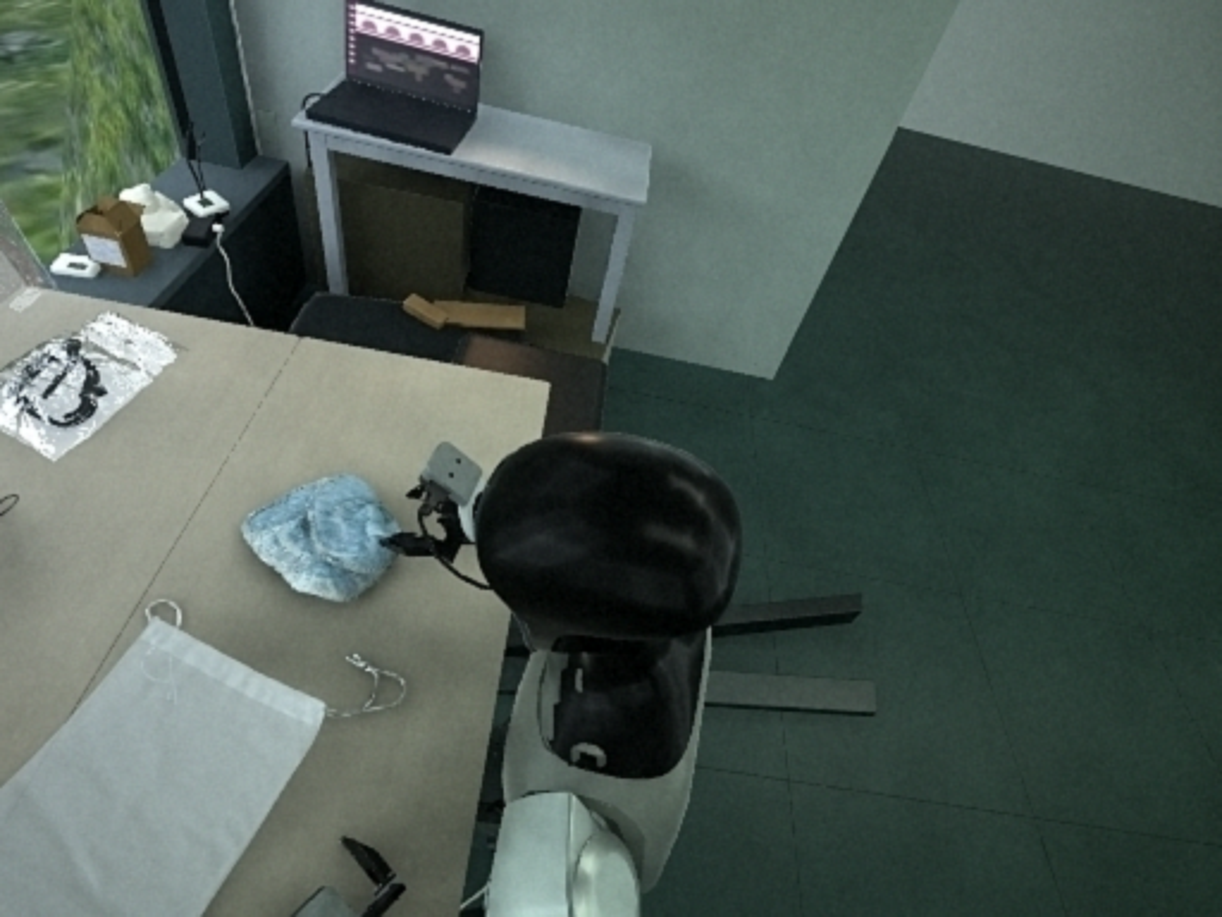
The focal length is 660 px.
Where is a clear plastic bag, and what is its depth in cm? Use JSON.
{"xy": [68, 402], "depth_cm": 82.9}
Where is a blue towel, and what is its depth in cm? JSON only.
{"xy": [344, 519], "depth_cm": 78.8}
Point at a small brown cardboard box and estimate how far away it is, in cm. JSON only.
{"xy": [120, 220], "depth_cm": 146.8}
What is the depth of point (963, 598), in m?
1.951
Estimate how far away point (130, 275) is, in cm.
153.4
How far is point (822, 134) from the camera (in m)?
1.847
